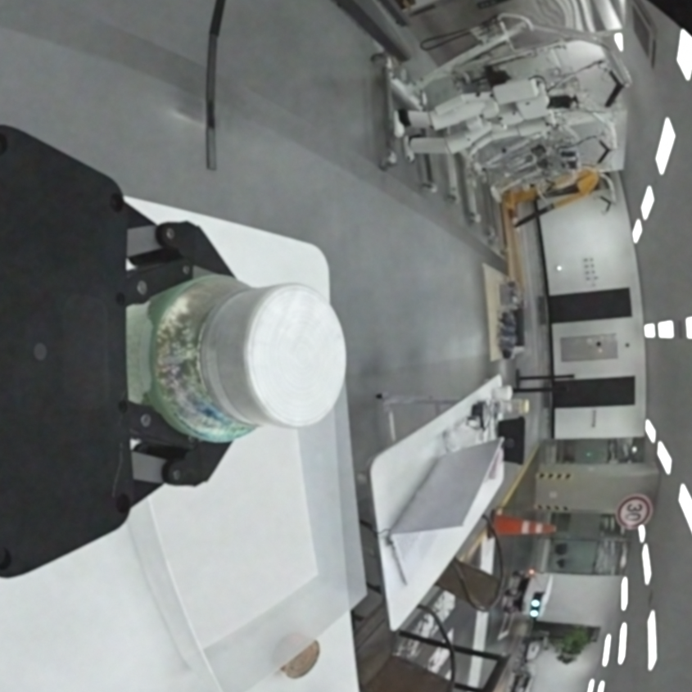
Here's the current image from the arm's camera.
The camera sees the spot at pixel (308, 271) at a depth of 54.4 centimeters.
In the real scene, the spot at pixel (287, 228) and the chair at (395, 674) are separated by 214.2 centimeters, point to point.
The spot at pixel (26, 268) and the spot at pixel (190, 92) sit about 155.8 centimeters from each other.
The camera sees the laptop at (463, 470) at a depth of 95.4 centimeters.
The z-distance from the camera to the spot at pixel (94, 40) is 78.0 centimeters.
Along the camera's viewing axis, the chair at (395, 674) is 128.3 centimeters out.
